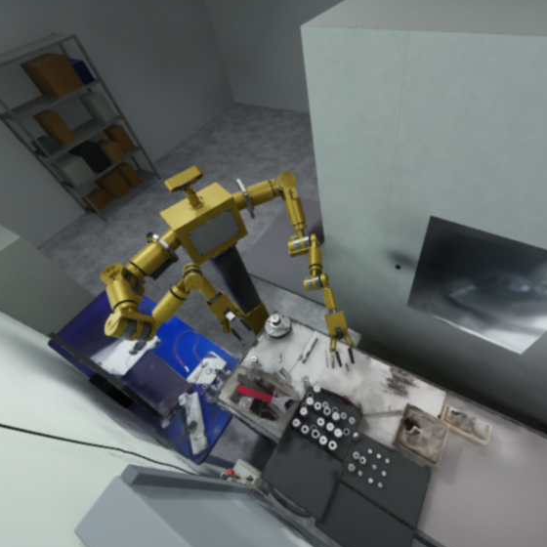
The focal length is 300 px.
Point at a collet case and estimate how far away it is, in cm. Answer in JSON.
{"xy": [343, 517], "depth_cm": 102.2}
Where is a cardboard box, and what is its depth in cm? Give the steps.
Position in the image: (418, 438)
Edge pixels: (412, 455), (432, 415)
Apparent size = sqrt((432 - 412)^2 + (455 - 415)^2) = 45 px
Physical size: about 16.6 cm
Distance = focal length * physical size / apparent size = 300 * 16.6 / 45 = 110.7 cm
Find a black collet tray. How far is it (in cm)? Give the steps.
Position in the image: (310, 481)
Edge pixels: (280, 439), (342, 464)
Apparent size = sqrt((342 - 280)^2 + (464 - 439)^2) = 67 px
Physical size: about 25.6 cm
Distance = focal length * physical size / apparent size = 300 * 25.6 / 67 = 114.6 cm
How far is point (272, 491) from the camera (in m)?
1.081
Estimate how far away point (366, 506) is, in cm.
103.2
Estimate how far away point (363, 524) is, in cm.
100.5
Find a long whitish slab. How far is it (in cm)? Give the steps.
Position in the image: (192, 411)
Edge pixels: (188, 393), (200, 452)
Apparent size = sqrt((200 - 188)^2 + (452 - 393)^2) = 60 px
Physical size: about 30.2 cm
Distance = focal length * physical size / apparent size = 300 * 30.2 / 60 = 151.0 cm
